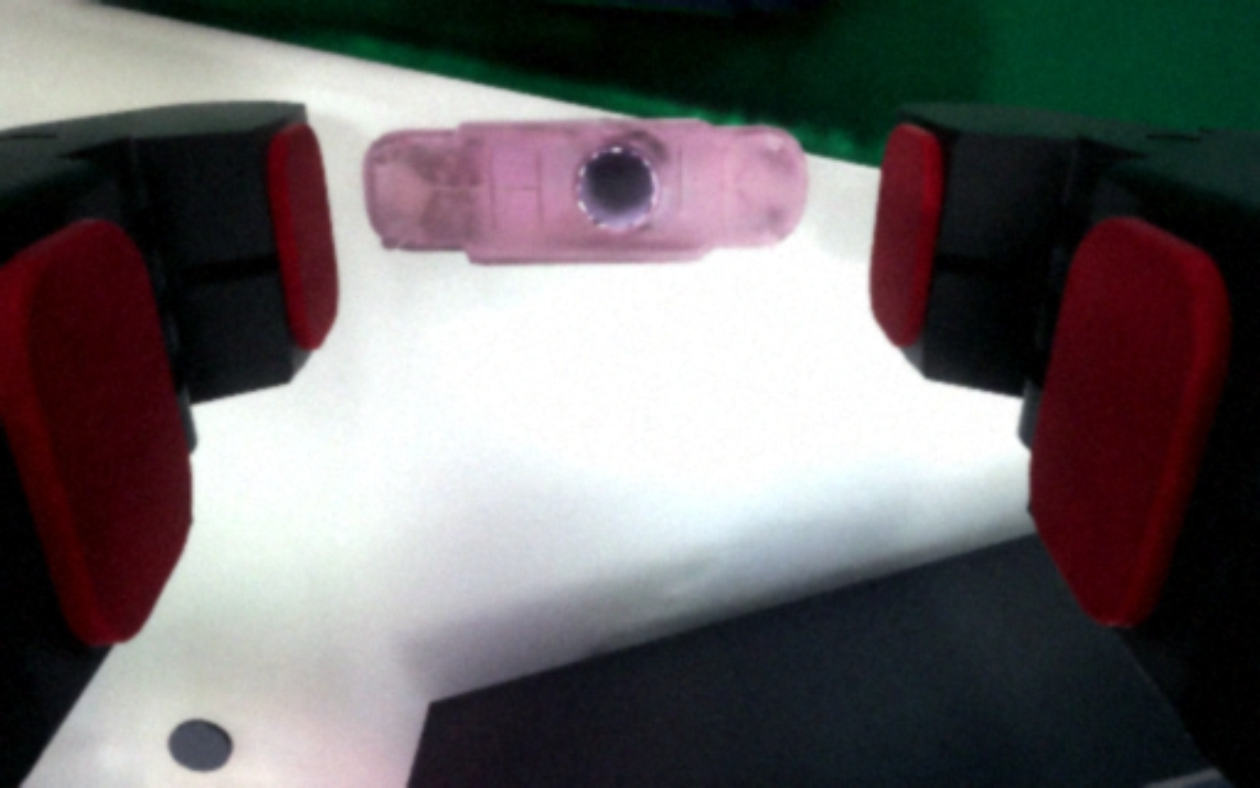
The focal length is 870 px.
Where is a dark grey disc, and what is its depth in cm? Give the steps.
Pixel: (188, 737)
Endpoints: (172, 732), (228, 760)
Apparent span = √((228 - 172)² + (760 - 732)²) = 63 px
True span ≈ 1.6 cm
Depth = focal length · true span / apparent span = 870 · 1.6 / 63 = 22.1 cm
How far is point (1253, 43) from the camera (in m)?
0.182
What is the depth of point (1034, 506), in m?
0.094
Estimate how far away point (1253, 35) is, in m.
0.182
